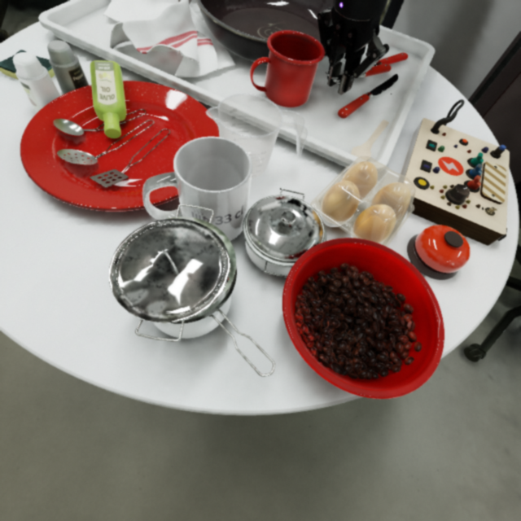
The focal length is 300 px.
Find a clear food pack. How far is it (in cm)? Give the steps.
Location: (361, 205)
Opposite edges: (344, 231), (389, 168)
Size in pixels = √((389 - 344)² + (231 - 168)²) = 77 px
True size ≈ 9.7 cm
Depth = focal length × true size / size in pixels = 300 × 9.7 / 77 = 37.8 cm
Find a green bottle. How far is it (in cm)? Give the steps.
Location: (109, 107)
Opposite edges: (104, 61), (113, 138)
Size in pixels = √((113 - 104)² + (138 - 61)²) = 78 px
True size ≈ 11.7 cm
Depth = focal length × true size / size in pixels = 300 × 11.7 / 78 = 45.0 cm
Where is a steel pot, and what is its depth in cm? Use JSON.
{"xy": [195, 327], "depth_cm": 28.3}
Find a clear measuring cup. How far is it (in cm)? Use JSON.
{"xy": [237, 116], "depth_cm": 41.2}
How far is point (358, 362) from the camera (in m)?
0.30
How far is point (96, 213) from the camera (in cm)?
37.6
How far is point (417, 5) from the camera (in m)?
1.57
